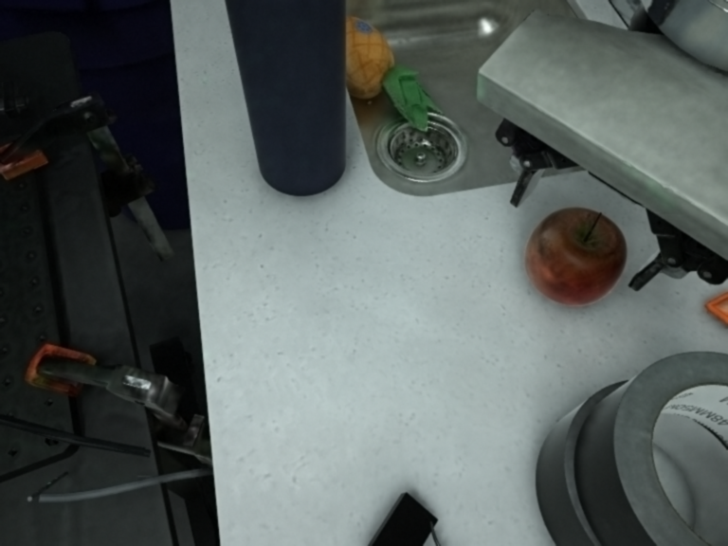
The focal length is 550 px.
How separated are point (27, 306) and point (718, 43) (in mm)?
446

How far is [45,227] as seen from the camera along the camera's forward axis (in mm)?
452

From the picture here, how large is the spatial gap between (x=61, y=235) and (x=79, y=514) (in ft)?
0.736

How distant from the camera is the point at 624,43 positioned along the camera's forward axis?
0.654 ft

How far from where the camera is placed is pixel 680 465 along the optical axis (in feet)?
1.117

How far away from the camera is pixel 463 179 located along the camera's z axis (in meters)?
0.653

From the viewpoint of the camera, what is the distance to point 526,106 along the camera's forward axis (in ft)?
0.655

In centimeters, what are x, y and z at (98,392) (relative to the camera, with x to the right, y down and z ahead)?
(-18.9, 8.5, 39.0)

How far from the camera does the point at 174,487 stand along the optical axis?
94.1 centimetres

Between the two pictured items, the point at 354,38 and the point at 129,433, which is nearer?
the point at 129,433

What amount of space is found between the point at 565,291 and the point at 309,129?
206 millimetres

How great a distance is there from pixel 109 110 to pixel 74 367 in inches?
10.07

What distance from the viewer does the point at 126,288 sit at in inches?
54.34

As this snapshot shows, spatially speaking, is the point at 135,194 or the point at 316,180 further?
the point at 135,194

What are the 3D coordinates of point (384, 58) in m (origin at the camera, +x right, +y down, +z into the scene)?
(0.025, -0.260, 0.666)

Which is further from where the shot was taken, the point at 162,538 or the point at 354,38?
the point at 354,38

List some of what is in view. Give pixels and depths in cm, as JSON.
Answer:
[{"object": "plush pineapple", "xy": [364, 79], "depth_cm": 66.6}, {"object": "dark blue bottle", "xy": [291, 150], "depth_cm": 39.3}, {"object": "red apple", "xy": [584, 263], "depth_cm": 35.5}]

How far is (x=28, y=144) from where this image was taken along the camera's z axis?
1.530ft
